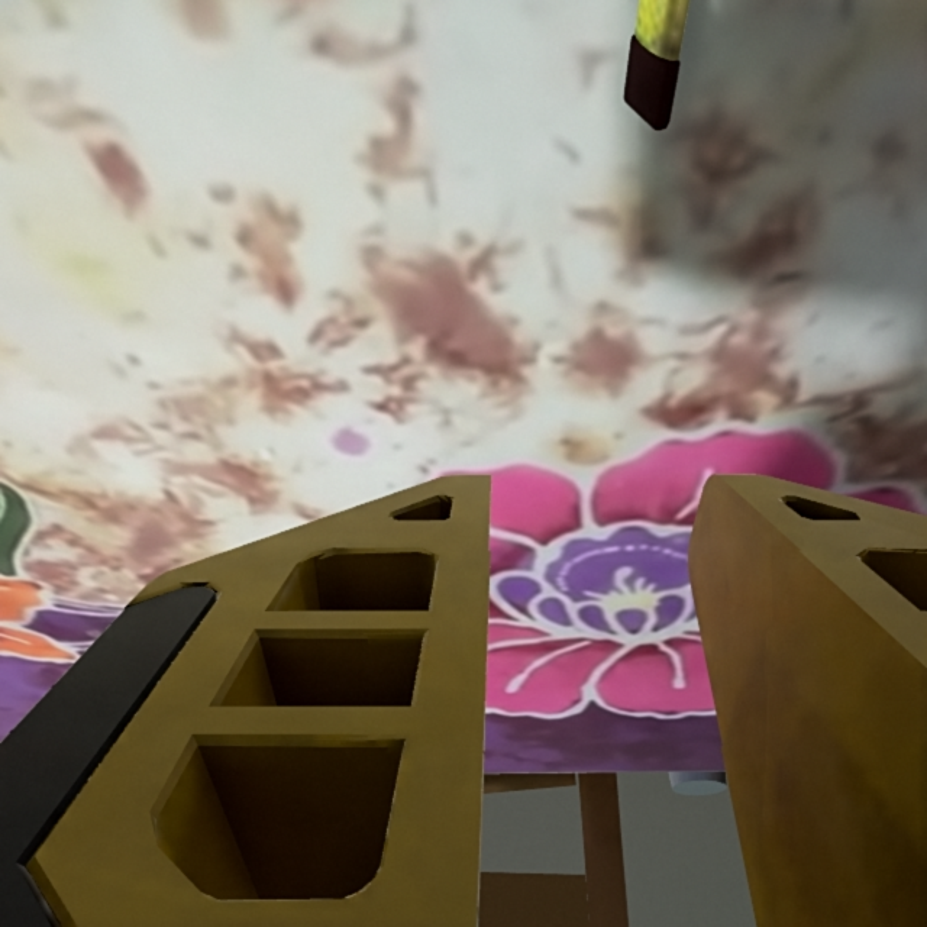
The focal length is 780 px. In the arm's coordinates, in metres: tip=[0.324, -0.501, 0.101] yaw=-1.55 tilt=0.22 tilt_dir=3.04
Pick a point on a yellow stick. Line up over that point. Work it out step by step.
Yellow stick: pixel (653, 78)
Going straight down, the gripper lands at: (564, 188)
Error right in the picture: about 0.009 m
Error up in the picture: about 0.021 m
Picture right, in the arm's axes = (cos(yaw), sin(yaw)) = (cos(-1.55), sin(-1.55)) = (0.021, -1.000)
Picture up, in the arm's axes = (-sin(yaw), cos(yaw)) = (1.000, 0.021)
Move = error right * picture right + error up * picture up = 0.009 * (0.021, -1.000) + 0.021 * (1.000, 0.021) = (0.021, -0.009) m
Target = tip + move = (0.324, -0.501) + (0.021, -0.009) = (0.345, -0.510) m
Length of the move = sqrt(0.021^2 + (-0.009)^2) = 0.023 m
Already lined up (within 0.02 m)? 0.023 >= 0.02, so no
